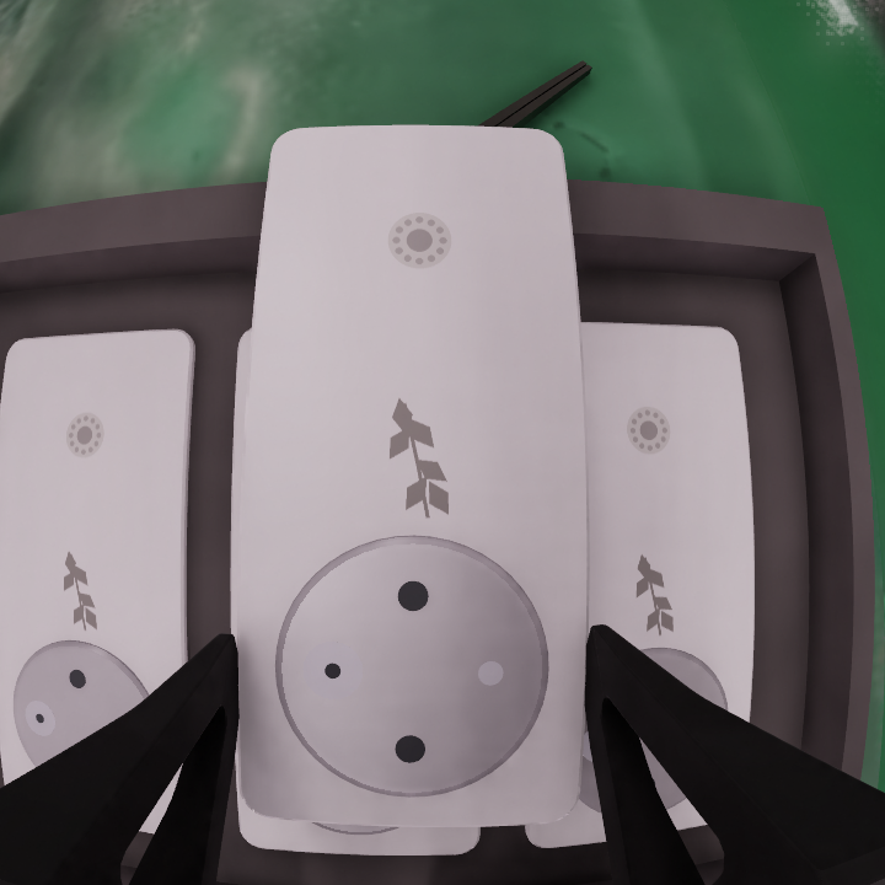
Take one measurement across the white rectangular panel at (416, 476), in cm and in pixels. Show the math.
Actual size ≈ 7.1 cm
Opposite edges: (242, 476), (588, 476)
Apparent size = 588 − 242 = 346 px
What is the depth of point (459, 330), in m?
0.13
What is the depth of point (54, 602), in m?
0.17
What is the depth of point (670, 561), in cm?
16.8
